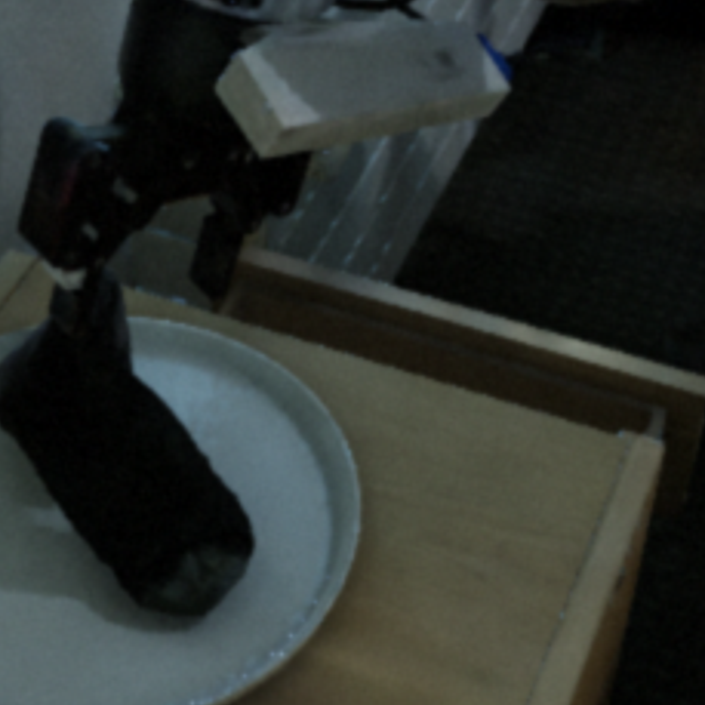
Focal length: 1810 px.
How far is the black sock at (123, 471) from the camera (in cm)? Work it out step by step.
True size ≈ 16.2 cm
Opposite edges: (42, 323), (204, 618)
Size in pixels = √((204 - 42)² + (618 - 323)²) = 337 px
Distance = focal length · true size / size in pixels = 1810 · 16.2 / 337 = 87.0 cm
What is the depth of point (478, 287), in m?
2.069
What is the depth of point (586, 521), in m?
0.919
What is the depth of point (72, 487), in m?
0.850
